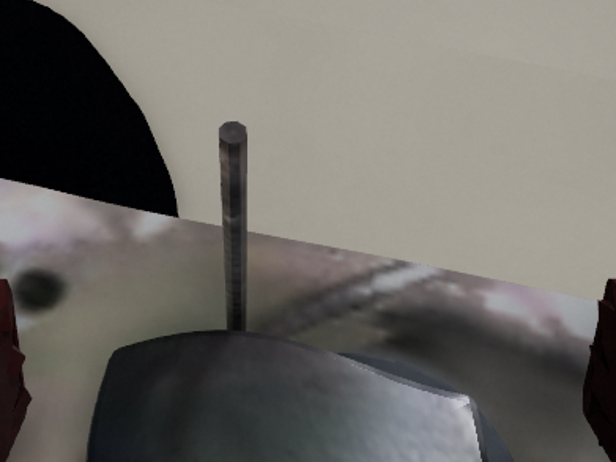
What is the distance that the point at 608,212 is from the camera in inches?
15.86

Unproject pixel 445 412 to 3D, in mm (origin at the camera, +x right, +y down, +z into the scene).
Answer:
(16, 22, 97)

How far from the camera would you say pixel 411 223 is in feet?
1.292

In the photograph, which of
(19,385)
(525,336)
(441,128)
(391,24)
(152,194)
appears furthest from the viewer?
(391,24)

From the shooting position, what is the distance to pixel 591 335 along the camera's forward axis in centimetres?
11.2

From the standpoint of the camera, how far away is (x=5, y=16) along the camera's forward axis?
44.4 cm

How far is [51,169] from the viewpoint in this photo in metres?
0.385

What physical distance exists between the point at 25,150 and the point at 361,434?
332mm

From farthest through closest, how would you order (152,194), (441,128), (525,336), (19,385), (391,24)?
(391,24) > (441,128) > (152,194) > (525,336) > (19,385)

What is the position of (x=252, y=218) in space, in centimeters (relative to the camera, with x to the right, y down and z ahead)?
(-2.7, -0.6, 39.1)

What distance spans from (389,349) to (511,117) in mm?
345

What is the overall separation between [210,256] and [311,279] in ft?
0.052

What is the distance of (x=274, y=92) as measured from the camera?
0.437 metres

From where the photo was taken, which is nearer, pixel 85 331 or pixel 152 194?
pixel 85 331

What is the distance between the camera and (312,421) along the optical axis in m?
0.096

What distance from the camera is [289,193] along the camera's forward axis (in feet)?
1.313

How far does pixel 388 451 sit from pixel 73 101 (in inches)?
14.00

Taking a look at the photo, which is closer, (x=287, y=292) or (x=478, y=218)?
(x=287, y=292)

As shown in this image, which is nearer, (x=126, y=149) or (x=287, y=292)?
(x=287, y=292)

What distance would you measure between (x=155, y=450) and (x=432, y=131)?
352 millimetres

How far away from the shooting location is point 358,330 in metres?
0.113

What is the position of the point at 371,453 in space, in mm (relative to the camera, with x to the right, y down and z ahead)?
(7, 26, 94)

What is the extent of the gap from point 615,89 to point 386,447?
40.1 centimetres
